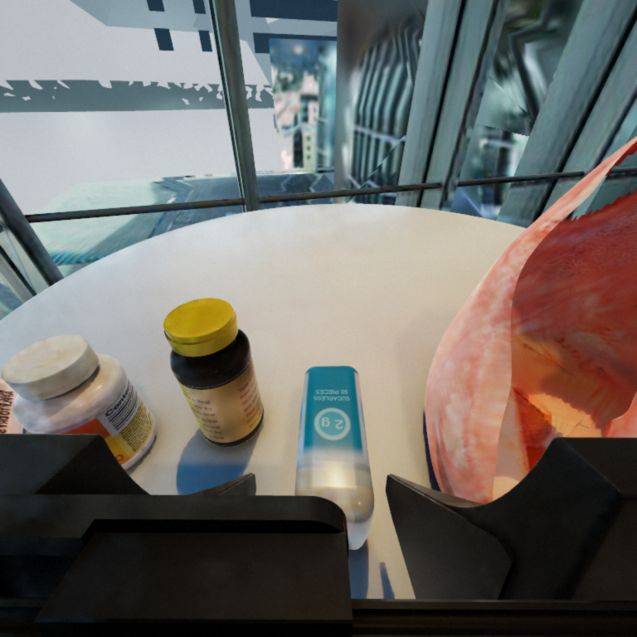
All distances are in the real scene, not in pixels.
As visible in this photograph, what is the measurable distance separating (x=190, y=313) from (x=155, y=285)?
0.29 metres

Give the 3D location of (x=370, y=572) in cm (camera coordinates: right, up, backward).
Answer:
(2.9, -14.0, -15.5)

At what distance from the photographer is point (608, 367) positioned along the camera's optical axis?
27.0cm

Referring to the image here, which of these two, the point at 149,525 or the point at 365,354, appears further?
the point at 365,354

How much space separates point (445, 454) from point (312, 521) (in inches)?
6.61

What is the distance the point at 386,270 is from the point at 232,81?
99.0 centimetres

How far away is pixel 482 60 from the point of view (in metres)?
1.12

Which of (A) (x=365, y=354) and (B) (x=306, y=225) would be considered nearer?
(A) (x=365, y=354)

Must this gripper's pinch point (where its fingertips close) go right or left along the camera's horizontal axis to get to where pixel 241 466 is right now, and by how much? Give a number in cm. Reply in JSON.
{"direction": "left", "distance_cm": 5.6}

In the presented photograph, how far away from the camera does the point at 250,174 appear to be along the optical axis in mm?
1146

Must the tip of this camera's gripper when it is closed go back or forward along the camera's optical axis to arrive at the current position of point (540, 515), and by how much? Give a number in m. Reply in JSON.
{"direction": "back", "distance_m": 0.093}

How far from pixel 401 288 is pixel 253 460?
29.0 centimetres

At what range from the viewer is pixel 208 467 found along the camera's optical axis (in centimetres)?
20.1

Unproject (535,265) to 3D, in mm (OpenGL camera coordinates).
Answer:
(209, 52, -271)

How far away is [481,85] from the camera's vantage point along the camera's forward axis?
117.1 cm

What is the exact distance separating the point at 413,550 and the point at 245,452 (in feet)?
0.45

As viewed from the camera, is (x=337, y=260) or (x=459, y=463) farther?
(x=337, y=260)

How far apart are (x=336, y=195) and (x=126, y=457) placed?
52.96 inches

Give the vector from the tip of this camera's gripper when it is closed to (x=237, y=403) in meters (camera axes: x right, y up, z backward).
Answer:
(-0.055, 0.026, -0.044)

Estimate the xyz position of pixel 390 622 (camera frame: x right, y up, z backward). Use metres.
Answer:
(0.008, -0.033, -0.030)

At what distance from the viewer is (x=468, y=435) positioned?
0.16 meters

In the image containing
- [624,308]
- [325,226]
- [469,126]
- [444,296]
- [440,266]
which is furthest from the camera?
[469,126]

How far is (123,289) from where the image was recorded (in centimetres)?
39.9

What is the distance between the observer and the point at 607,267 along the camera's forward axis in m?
0.25

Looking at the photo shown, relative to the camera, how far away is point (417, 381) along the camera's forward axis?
0.856 ft

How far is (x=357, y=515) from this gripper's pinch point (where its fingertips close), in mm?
23

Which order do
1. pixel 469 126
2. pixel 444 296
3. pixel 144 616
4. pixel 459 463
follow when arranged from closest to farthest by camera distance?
pixel 144 616
pixel 459 463
pixel 444 296
pixel 469 126
